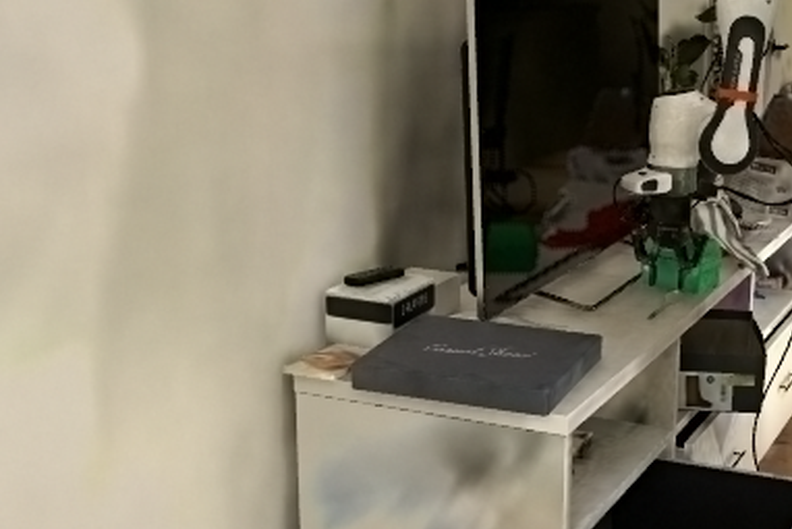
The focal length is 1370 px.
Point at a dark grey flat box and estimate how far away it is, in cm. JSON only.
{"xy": [465, 376], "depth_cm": 196.8}
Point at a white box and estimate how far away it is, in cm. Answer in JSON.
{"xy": [361, 326], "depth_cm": 217.2}
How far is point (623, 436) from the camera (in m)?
2.420
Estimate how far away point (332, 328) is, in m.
2.194
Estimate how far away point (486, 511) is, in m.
2.013
